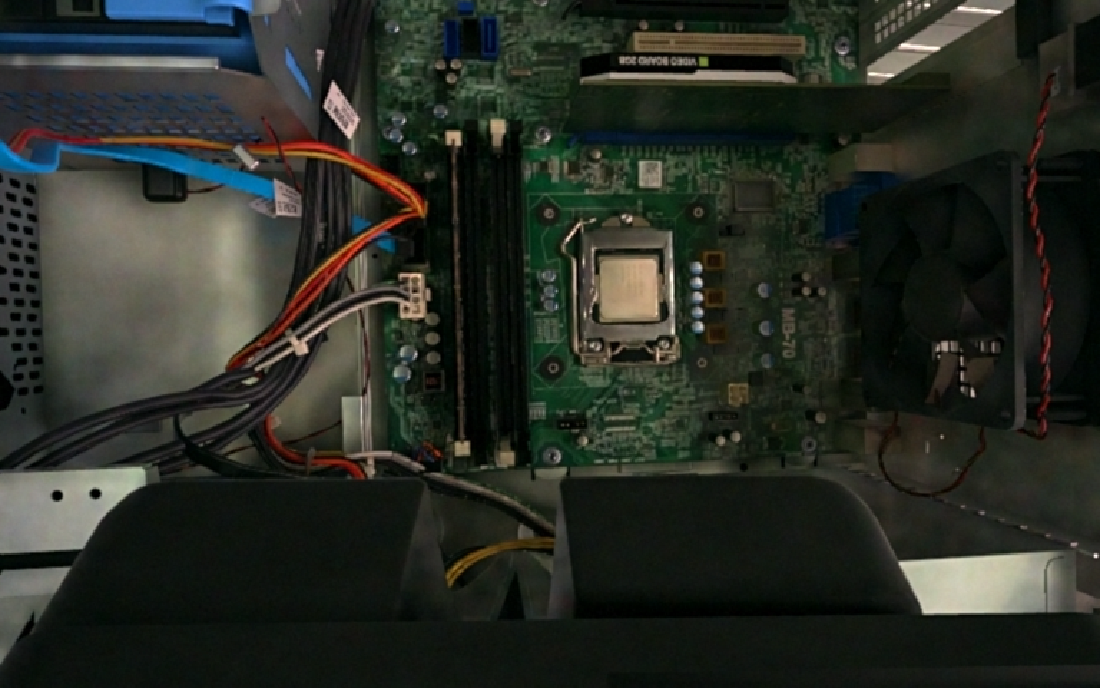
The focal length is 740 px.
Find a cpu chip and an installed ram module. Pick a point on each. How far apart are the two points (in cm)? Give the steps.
Cpu chip: pixel (629, 275), depth ≈ 35.9 cm
Installed ram module: pixel (460, 379), depth ≈ 32.4 cm
Difference across the image ≈ 9.1 cm
Depth difference = 35.9 − 32.4 = 3.5 cm
Total distance = √(difference across the image² + depth difference²) = √(9.1² + 3.5²) = 9.7 cm
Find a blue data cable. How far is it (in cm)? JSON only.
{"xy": [292, 205], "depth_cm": 31.0}
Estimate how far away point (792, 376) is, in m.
0.377
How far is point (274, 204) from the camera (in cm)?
31.5
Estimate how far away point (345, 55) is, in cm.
32.8
